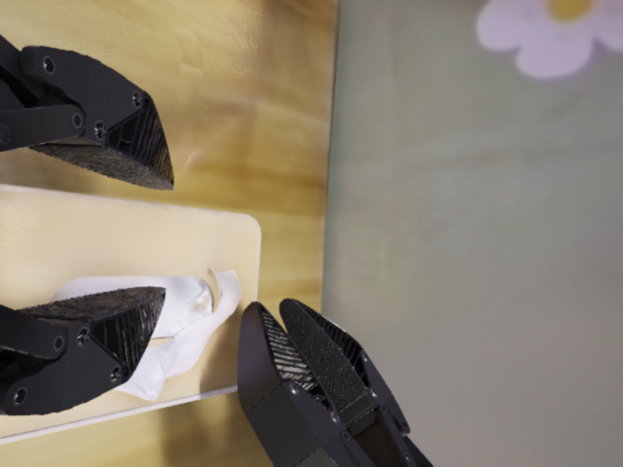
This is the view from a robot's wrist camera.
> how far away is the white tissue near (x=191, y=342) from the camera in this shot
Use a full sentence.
From where the picture was taken, the white tissue near (x=191, y=342) is about 0.221 m away.
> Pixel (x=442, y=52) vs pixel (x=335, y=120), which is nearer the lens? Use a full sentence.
From the camera's viewpoint, the closer of pixel (x=442, y=52) and pixel (x=335, y=120) is pixel (x=442, y=52).
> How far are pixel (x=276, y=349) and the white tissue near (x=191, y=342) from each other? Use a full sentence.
The distance of pixel (x=276, y=349) from the white tissue near (x=191, y=342) is about 0.050 m.
